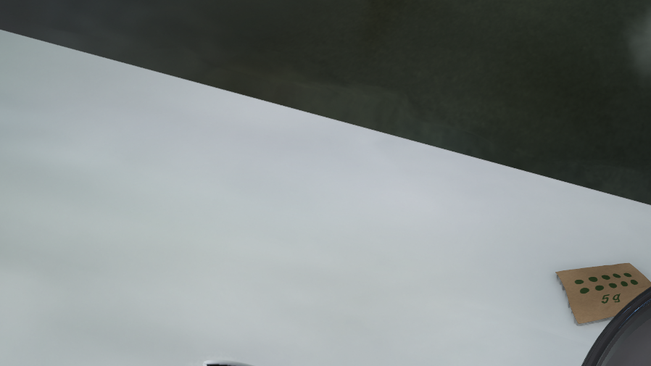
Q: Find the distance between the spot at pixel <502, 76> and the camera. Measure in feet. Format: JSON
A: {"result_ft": 7.8}
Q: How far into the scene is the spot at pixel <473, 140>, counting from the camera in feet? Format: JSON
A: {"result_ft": 7.1}
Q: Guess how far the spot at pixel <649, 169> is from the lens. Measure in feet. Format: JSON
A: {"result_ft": 6.8}
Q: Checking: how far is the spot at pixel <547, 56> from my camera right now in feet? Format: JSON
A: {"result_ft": 7.9}
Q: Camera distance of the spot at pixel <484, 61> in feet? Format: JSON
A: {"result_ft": 7.9}
